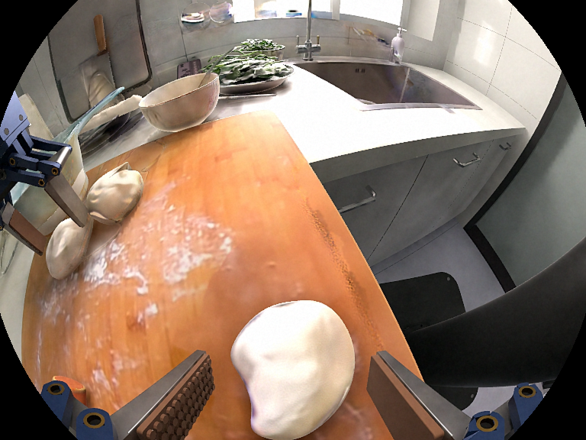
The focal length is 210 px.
**How far off are the gripper fingertips from the light blue container near (72, 164) in cm?**
roughly 29.4 centimeters

**The surface at (249, 325) sits on which side of the fingers, left or right?**
left

**L/R offset to the dough ball near (62, 257) from the tips in cm?**
21.2 centimeters left

**what sideways move puts the gripper in line with the cream sauce bowl near (161, 110) in cm?**
17.6 centimeters left

**How far is the surface at (230, 147) displaced vertically from the end effector's aim, in the end effector frame in cm?**
16.7 centimeters up

